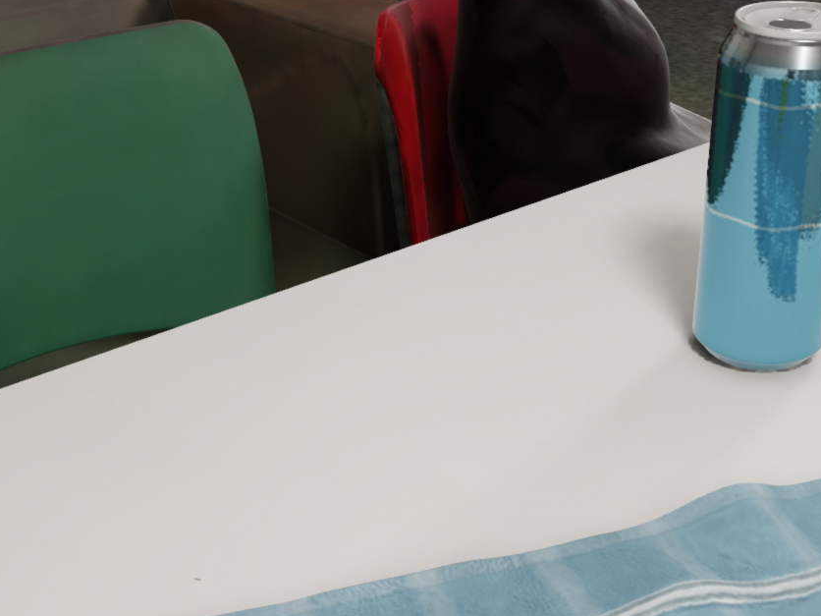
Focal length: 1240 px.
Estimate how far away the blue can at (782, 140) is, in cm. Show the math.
Physical size ~ 17.1 cm
Opposite edges: (754, 369), (800, 1)
Apparent size = sqrt((800 - 754)**2 + (369 - 1)**2) = 371 px
Depth = focal length * physical size / apparent size = 1240 * 17.1 / 371 = 57.2 cm
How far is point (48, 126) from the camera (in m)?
1.01
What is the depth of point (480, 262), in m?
0.73
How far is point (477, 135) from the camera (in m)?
1.11
